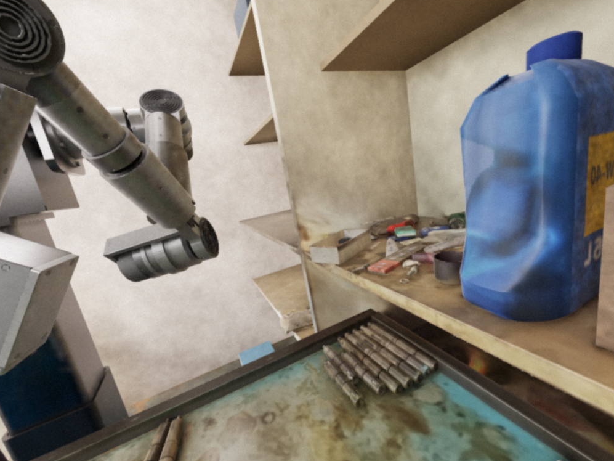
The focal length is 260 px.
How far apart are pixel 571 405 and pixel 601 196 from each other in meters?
0.618

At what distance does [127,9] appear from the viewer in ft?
4.408

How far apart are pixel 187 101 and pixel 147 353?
1528 mm

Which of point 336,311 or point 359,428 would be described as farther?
point 336,311

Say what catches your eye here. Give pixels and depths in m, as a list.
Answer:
- long segmented metal cylinder (407, 346): 0.421 m
- open box (355, 246): 0.615 m
- short segmented metal cylinder (352, 392): 0.354 m

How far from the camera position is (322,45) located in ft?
2.250

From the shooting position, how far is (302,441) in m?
0.317

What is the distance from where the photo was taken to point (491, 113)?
0.951 ft

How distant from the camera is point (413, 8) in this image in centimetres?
48.0

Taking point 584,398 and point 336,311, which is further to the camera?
point 336,311

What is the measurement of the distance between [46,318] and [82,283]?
1.571 m

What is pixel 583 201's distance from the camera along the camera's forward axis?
10.25 inches

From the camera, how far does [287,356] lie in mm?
447

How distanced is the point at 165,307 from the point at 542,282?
1.770 metres

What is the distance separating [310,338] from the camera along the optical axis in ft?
1.580

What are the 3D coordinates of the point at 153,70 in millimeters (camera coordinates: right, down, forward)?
(-844, -877, 1418)

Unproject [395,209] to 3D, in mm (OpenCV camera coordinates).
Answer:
(295, -68, 855)

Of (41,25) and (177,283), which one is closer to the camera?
(41,25)
